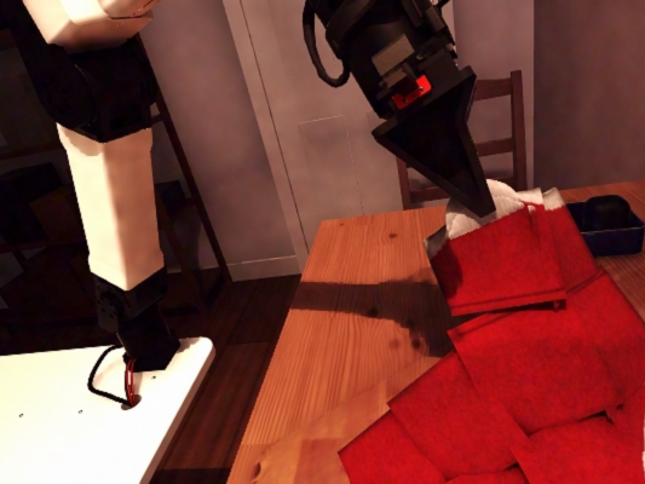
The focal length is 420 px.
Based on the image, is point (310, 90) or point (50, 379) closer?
point (50, 379)

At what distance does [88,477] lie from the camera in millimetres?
461

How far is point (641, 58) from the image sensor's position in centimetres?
90.8

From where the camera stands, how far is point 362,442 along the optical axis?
1.126 ft

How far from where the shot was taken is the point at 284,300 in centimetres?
210.1

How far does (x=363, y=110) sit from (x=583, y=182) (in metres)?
0.938

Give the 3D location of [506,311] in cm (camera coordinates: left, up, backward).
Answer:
(-12.1, -4.6, -26.9)

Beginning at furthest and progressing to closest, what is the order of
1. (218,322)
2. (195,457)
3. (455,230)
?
(218,322) → (195,457) → (455,230)

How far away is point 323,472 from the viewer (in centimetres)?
41.9

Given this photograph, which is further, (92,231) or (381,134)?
(92,231)

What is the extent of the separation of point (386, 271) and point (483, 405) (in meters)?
0.452

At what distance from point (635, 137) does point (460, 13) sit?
0.946 meters

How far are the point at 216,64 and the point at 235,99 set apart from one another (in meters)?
0.163

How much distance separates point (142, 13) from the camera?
0.358m

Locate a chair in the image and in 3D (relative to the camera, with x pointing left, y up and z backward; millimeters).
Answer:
(516,138), at (-612, 326, -1290)

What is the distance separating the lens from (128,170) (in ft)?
1.432

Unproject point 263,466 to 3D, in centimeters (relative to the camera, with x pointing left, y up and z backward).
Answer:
(6.1, -23.5, -44.2)

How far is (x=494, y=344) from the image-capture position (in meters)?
0.271
